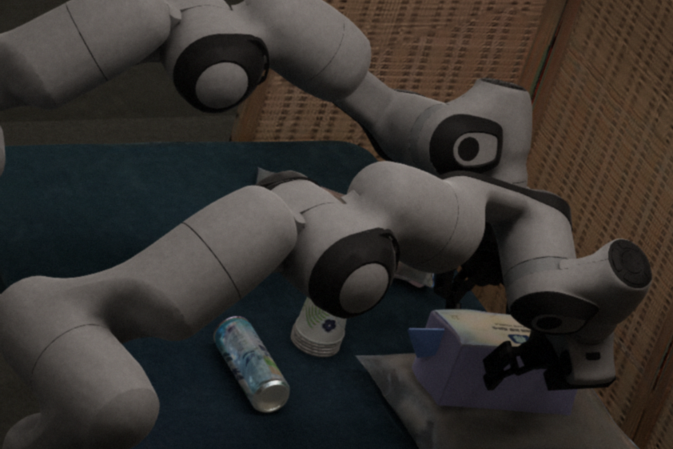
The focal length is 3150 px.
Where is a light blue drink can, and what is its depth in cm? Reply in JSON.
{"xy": [270, 390], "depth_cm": 416.5}
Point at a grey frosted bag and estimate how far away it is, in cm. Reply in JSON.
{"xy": [457, 442], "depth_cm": 417.9}
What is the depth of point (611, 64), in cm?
480.5
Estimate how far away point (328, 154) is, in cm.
476.4
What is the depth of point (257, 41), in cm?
390.8
